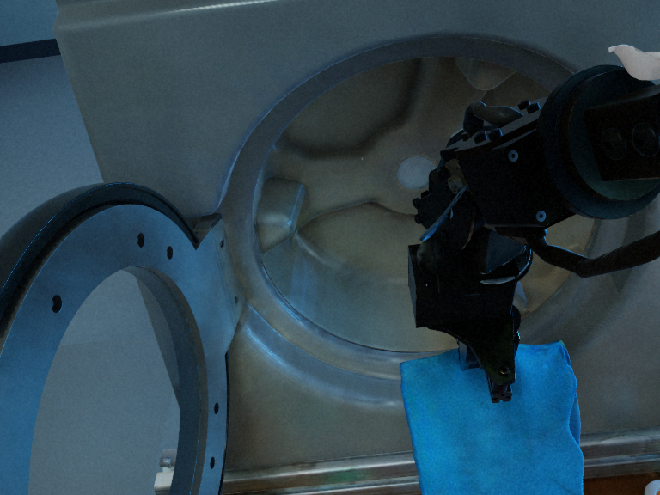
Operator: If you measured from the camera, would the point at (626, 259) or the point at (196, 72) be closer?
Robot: The point at (626, 259).
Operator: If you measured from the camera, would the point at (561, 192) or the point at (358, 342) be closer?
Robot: The point at (561, 192).
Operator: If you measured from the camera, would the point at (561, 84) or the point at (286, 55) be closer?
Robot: The point at (561, 84).
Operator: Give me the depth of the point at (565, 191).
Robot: Approx. 24.1 centimeters.
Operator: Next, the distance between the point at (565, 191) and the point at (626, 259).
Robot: Approx. 3.0 centimeters.
